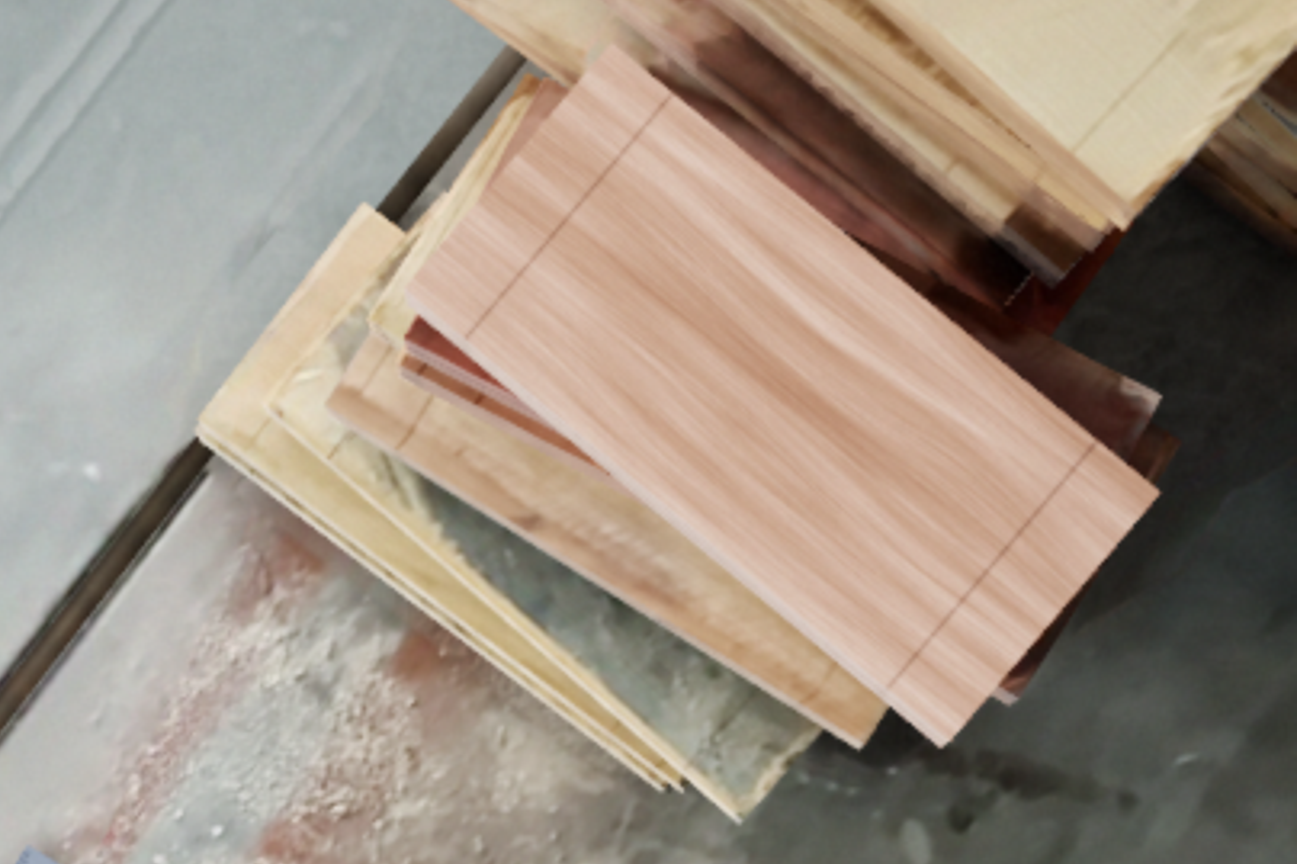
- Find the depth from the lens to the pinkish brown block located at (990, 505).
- about 96.8 centimeters
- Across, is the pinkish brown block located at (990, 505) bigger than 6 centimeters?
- yes
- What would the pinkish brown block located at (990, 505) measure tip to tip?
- about 17.7 centimeters
